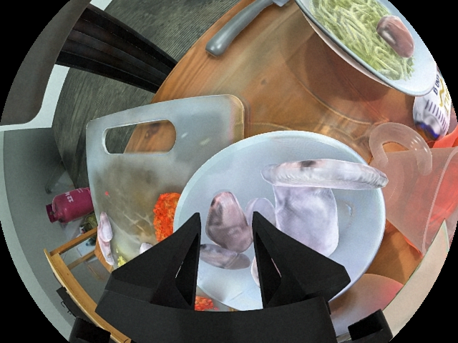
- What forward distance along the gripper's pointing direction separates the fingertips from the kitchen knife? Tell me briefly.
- About 0.080 meters.
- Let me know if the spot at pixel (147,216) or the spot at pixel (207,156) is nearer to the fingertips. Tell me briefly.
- The nearer one: the spot at pixel (207,156).
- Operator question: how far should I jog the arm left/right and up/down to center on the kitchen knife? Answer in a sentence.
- Shift it 0.023 meters to the right and 0.175 meters up.
